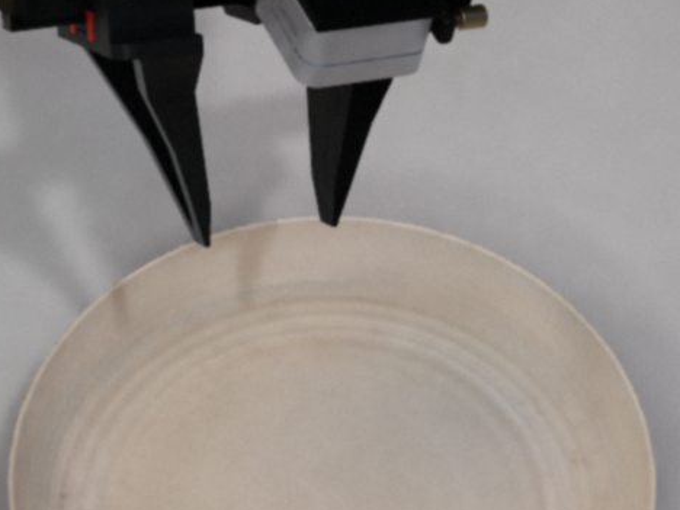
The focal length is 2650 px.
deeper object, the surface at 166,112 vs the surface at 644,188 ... surface at 644,188
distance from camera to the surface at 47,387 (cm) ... 96
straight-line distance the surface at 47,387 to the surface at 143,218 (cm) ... 12
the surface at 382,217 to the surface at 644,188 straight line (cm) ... 11
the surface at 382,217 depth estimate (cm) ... 106
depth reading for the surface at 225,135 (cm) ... 108
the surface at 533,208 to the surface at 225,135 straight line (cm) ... 13
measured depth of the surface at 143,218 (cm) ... 105
